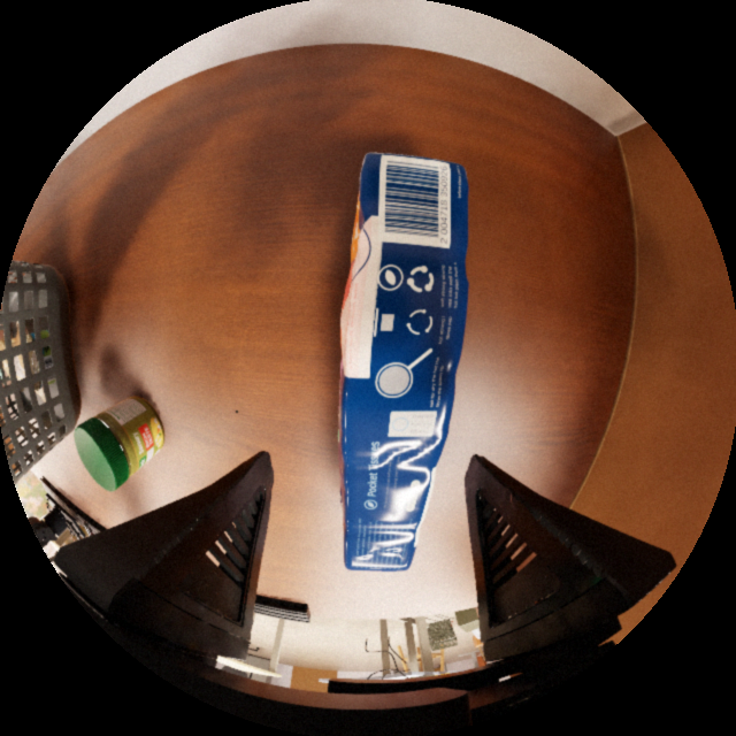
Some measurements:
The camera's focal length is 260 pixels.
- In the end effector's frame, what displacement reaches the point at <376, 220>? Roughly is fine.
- 0 in to the right, 4 in up and 2 in forward, relative to the hand.
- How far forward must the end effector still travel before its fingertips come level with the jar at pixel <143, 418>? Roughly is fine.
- 3 in forward.
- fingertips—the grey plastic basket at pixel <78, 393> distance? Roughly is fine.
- Around 15 in, I'd say.
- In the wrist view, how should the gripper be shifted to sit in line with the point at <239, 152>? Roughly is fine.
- Move 4 in to the left and 7 in up.
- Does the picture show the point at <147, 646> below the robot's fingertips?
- Yes.
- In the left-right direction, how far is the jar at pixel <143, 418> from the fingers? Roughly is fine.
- Should be 8 in to the left.
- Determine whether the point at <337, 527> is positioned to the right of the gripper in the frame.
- No.
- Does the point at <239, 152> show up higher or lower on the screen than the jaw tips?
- In the 2D image, the point at <239, 152> appears higher than the jaw tips.
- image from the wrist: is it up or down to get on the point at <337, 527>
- Move the hand down.
